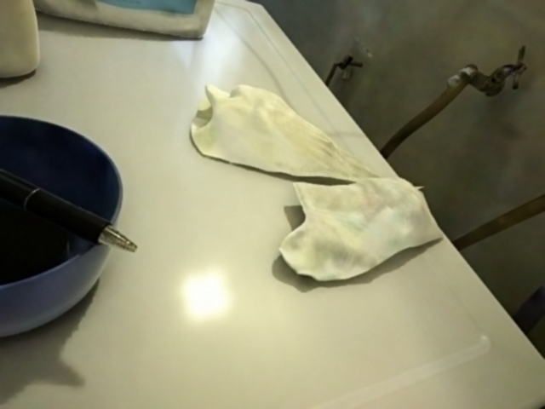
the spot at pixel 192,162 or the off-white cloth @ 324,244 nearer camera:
the off-white cloth @ 324,244
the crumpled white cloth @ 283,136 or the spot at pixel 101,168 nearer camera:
the spot at pixel 101,168
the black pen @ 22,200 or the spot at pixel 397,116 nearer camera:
the black pen @ 22,200
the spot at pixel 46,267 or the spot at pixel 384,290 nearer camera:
the spot at pixel 46,267
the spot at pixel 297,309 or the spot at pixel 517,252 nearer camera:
the spot at pixel 297,309
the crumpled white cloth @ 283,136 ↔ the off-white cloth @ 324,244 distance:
10.6 centimetres
